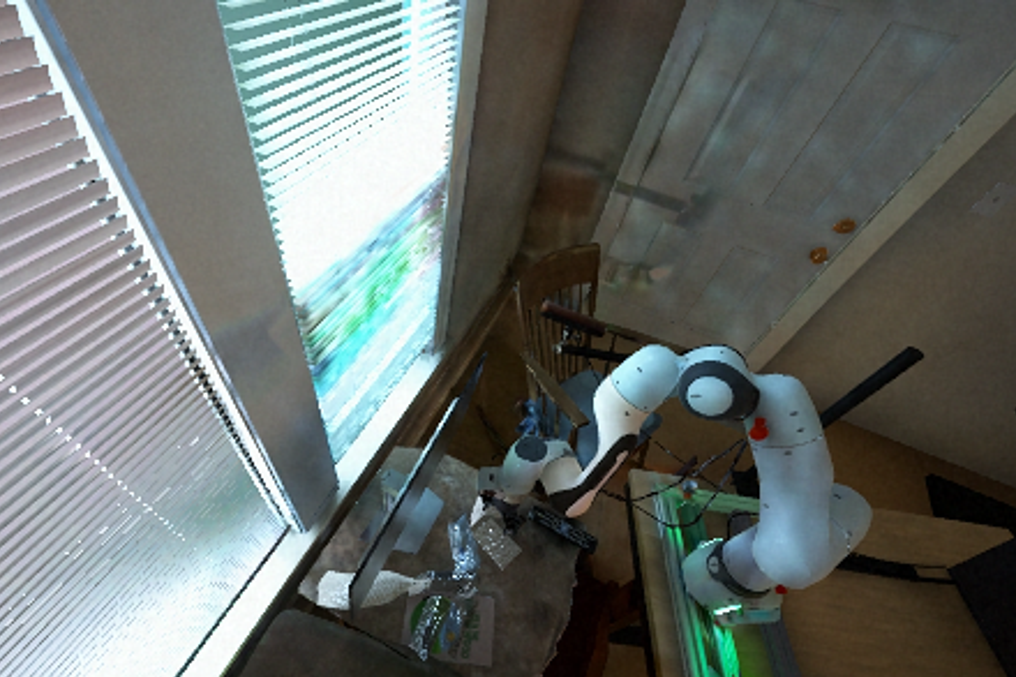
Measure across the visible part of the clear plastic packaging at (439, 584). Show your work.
Physical size ≈ 17.9 cm
Opposite edges: (413, 584), (482, 584)
Size in the image = 482 - 413 = 69 px
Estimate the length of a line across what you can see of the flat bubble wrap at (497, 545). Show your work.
Physical size ≈ 12.3 cm
Opposite edges: (480, 528), (512, 560)
Size in the image = sqrt((512 - 480)^2 + (560 - 528)^2) = 45 px
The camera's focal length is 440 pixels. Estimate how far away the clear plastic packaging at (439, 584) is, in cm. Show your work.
Depth = focal length * physical size / size in the image = 440 * 17.9 / 69 = 114.1 cm
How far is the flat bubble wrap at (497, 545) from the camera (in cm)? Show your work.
Depth = focal length * physical size / size in the image = 440 * 12.3 / 45 = 120.3 cm
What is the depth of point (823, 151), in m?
1.707
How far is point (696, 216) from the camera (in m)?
2.058
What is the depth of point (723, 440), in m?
2.278
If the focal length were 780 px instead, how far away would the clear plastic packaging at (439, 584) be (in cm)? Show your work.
Depth = focal length * physical size / size in the image = 780 * 17.9 / 69 = 202.3 cm
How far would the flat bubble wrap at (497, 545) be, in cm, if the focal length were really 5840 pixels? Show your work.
Depth = focal length * physical size / size in the image = 5840 * 12.3 / 45 = 1596.3 cm
